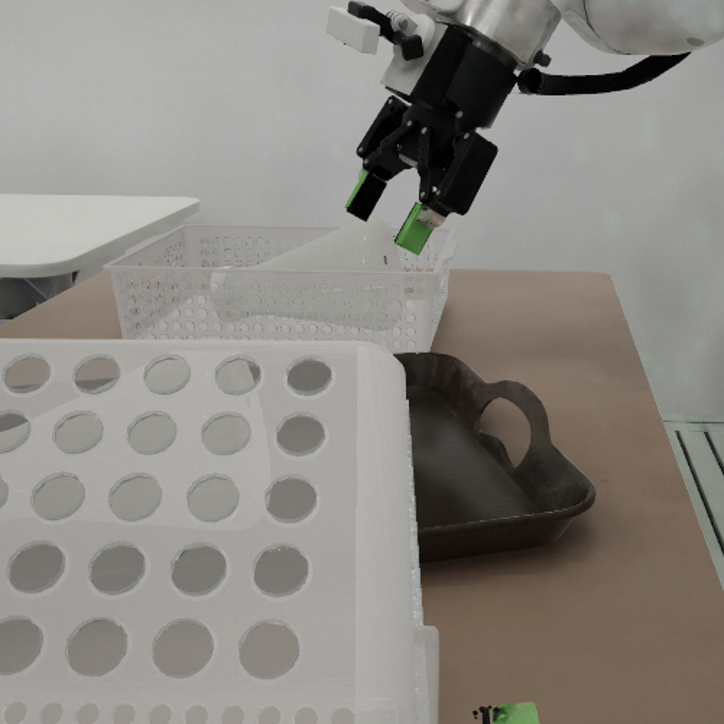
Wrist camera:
Give me the range from the camera to the white plastic basket at x=197, y=317. (Unit: m) Roughly is fine. Return JSON.
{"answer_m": 0.87}

Give me the range from the camera to pixel x=558, y=594. (Unit: m) Roughly is fine. Return JSON.
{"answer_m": 0.48}

Give me the range from the camera to the dark brown serving tray at x=447, y=444. (Unit: m) Roughly is fine. Return JSON.
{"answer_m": 0.65}

Give me the range from the camera to pixel x=467, y=83. (Unit: m) Roughly is fine. Return JSON.
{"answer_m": 0.76}

Give me the range from the camera to pixel x=528, y=622. (Unit: m) Roughly is fine. Return JSON.
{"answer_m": 0.46}

Give me the range from the camera to pixel x=44, y=270. (Unit: m) Roughly is fine. Return JSON.
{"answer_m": 1.24}

